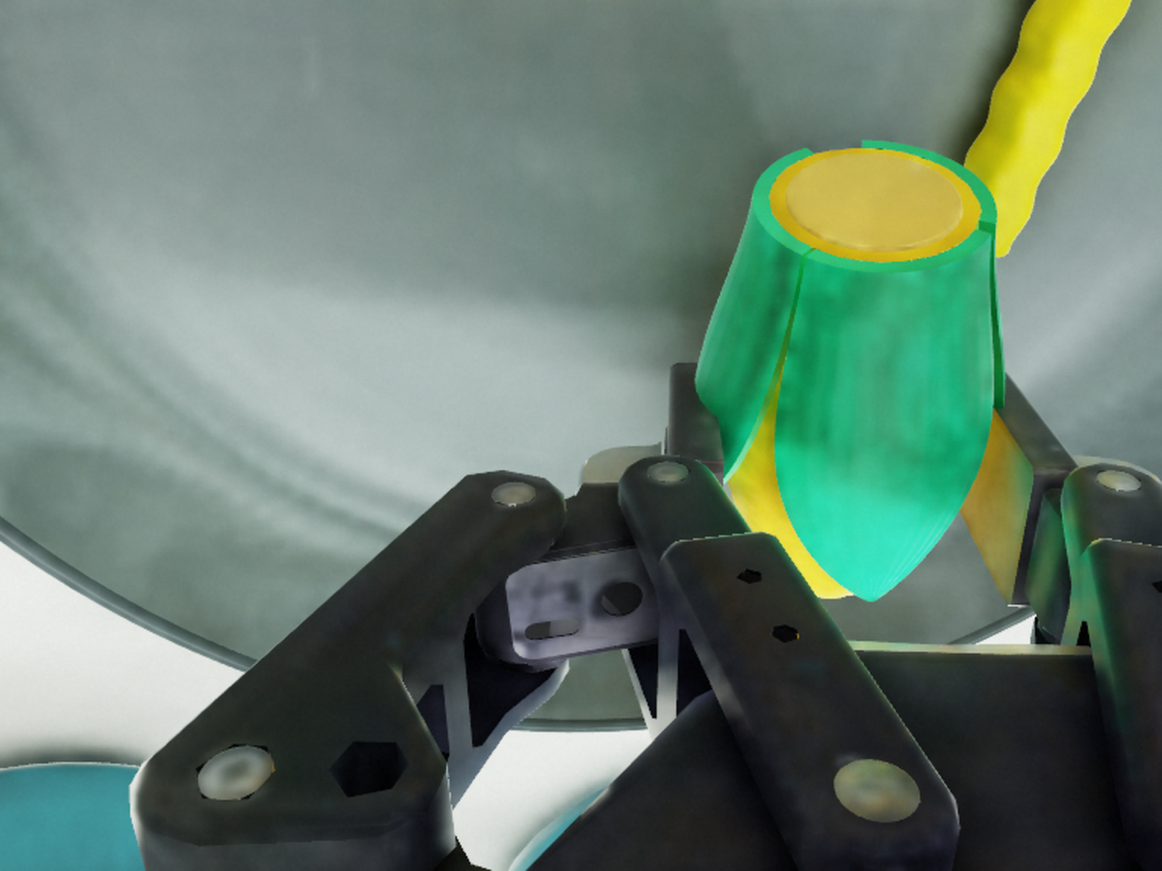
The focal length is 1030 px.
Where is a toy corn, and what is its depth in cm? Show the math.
Location: (860, 481)
Edge pixels: (711, 319), (992, 413)
Apparent size = √((992 − 711)² + (413 − 319)²) = 296 px
Real size ≈ 4.0 cm
Distance = focal length × real size ÷ apparent size = 1030 × 4.0 ÷ 296 = 13.9 cm
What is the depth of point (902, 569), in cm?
15.3
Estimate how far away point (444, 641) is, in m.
0.101
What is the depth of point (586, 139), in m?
0.160
